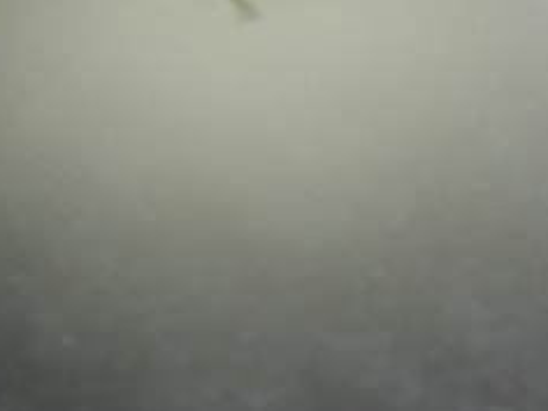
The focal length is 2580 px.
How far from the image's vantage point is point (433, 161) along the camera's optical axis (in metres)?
0.627

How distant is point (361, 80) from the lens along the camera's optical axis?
64.6 centimetres

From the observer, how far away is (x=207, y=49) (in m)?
0.652

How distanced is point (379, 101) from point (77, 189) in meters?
0.080

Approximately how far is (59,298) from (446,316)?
0.089 meters

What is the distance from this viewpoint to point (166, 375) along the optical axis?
57.9 centimetres

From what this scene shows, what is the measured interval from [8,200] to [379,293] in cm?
9.2

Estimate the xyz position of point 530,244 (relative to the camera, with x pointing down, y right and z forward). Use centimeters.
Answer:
(0.9, 6.1, 60.9)

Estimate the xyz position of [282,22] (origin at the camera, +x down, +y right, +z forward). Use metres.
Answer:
(-0.047, 0.002, 0.660)

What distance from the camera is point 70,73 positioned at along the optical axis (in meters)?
0.644

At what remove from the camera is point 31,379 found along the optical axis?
576 mm

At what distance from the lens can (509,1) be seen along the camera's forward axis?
66.8 cm

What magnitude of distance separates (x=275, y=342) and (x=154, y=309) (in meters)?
0.029

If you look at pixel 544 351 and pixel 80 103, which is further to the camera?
pixel 80 103

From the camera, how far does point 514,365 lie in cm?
58.4

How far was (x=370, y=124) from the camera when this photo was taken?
25.01 inches

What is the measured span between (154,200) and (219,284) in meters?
0.031

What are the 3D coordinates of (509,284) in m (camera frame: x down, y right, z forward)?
(0.018, 0.055, 0.600)

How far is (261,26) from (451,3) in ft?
0.165

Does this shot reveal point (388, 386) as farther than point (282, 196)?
No

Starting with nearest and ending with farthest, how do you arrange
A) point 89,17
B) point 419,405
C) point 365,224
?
1. point 419,405
2. point 365,224
3. point 89,17

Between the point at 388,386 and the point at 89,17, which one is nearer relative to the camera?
the point at 388,386

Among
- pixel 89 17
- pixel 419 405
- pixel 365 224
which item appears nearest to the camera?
pixel 419 405
